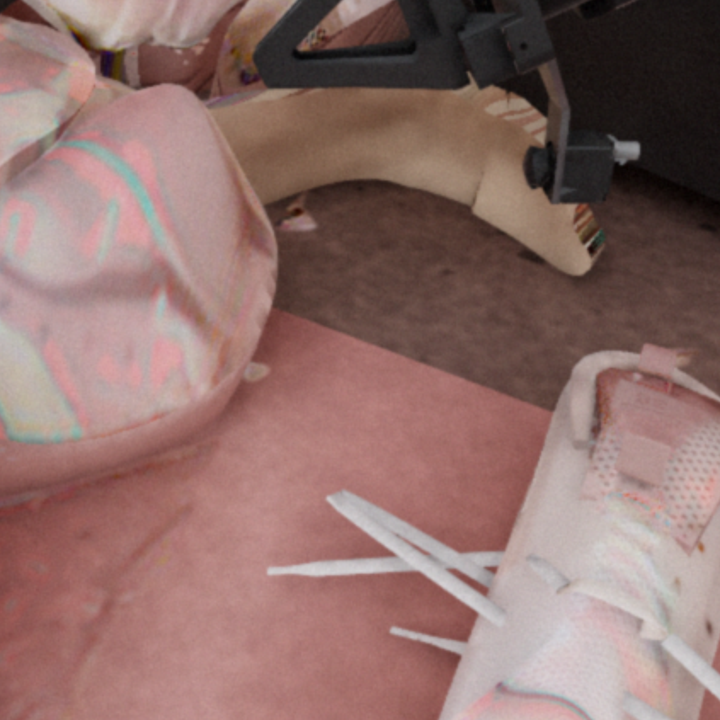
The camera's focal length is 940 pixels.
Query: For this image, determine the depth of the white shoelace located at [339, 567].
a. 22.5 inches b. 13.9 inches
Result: b. 13.9 inches
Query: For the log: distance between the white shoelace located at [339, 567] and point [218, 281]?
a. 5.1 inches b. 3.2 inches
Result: a. 5.1 inches
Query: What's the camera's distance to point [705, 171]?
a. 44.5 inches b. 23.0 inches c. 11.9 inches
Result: b. 23.0 inches
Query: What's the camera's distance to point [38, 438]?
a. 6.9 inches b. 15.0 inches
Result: b. 15.0 inches
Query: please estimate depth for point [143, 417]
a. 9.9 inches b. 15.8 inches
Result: b. 15.8 inches
